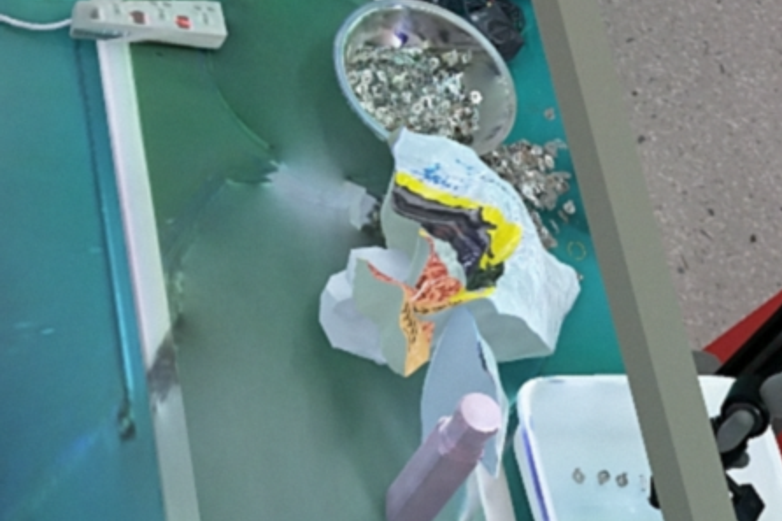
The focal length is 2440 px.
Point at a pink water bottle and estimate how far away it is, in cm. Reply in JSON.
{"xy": [426, 479], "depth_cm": 295.4}
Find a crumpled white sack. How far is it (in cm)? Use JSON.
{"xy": [456, 197], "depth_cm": 323.5}
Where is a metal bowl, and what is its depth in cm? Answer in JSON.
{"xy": [407, 34], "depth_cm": 346.2}
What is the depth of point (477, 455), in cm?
292.5
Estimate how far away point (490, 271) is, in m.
3.202
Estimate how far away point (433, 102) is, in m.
3.406
